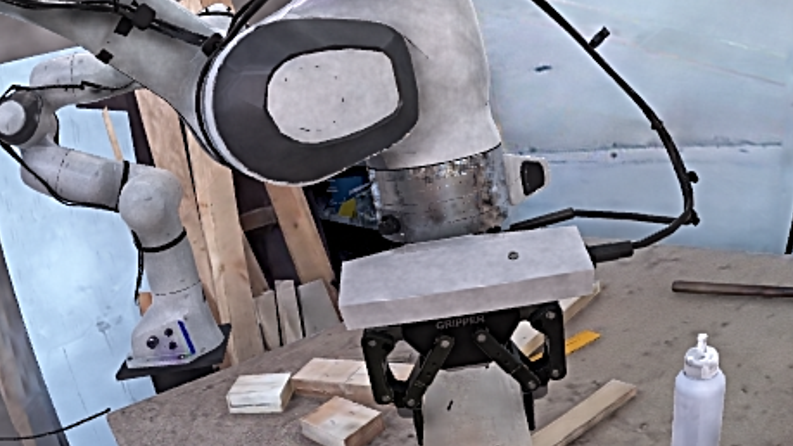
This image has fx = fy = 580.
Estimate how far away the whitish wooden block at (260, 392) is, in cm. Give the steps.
Actual size ≈ 11.3 cm
Edges: (226, 395), (293, 391)
Size in pixels = √((293 - 226)² + (395 - 391)²) = 67 px
Distance from the camera = focal length · actual size / size in pixels = 580 · 11.3 / 67 = 97.8 cm
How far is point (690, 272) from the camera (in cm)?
105.8
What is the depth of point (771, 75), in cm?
97.0
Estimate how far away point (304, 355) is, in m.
1.105
